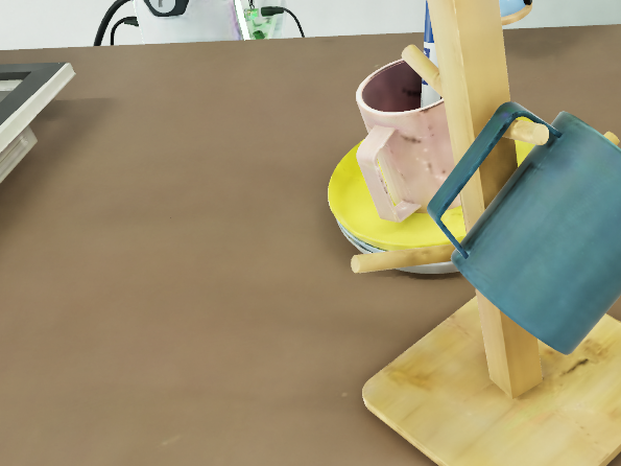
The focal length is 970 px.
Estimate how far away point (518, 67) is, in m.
0.944
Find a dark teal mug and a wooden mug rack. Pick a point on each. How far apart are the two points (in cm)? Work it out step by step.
Dark teal mug: at (591, 249), depth ~ 46.1 cm
Wooden mug rack: at (589, 399), depth ~ 61.0 cm
Offset across the image ~ 9.9 cm
Depth offset = 61.0 - 46.1 = 14.9 cm
Distance = sqrt(offset across the image**2 + depth offset**2) = sqrt(9.9**2 + 14.9**2) = 17.9 cm
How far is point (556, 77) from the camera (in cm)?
91.8
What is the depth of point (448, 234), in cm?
47.9
